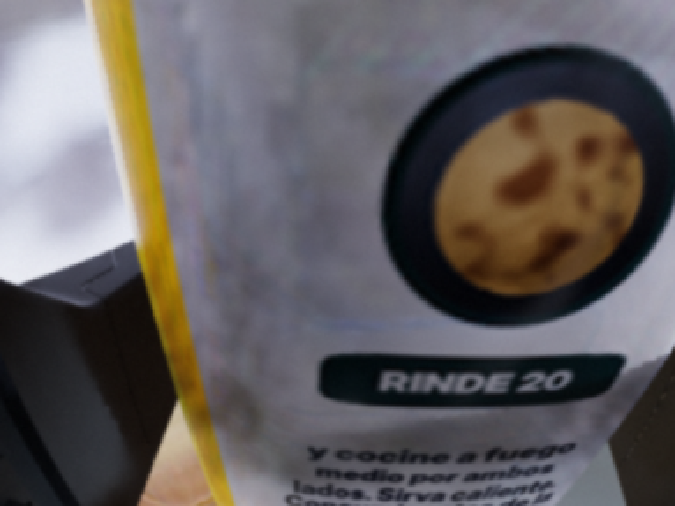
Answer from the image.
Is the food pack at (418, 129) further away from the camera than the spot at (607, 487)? No
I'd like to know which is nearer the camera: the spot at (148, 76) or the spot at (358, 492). The spot at (148, 76)
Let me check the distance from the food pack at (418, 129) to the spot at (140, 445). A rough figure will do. 7 centimeters
